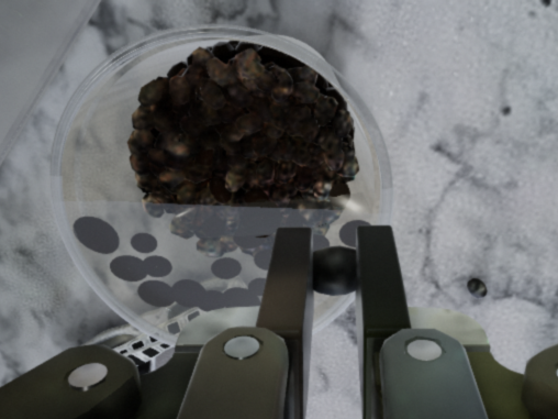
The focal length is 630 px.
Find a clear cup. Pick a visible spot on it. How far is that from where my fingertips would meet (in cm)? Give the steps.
Where the fingertips would meet: at (335, 271), depth: about 12.9 cm
Clear cup: at (153, 249), depth: about 18.5 cm
Forward = object depth - fingertip depth = 18.5 - 12.9 = 5.6 cm
Right of the fingertips: about -5.4 cm
Down from the fingertips: about -0.2 cm
Straight-line distance = sqrt(forward^2 + right^2 + down^2) = sqrt(5.6^2 + (-5.4)^2 + (-0.2)^2) = 7.8 cm
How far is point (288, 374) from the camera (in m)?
0.09
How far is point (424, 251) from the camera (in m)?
0.32
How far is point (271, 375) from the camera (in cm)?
7.8
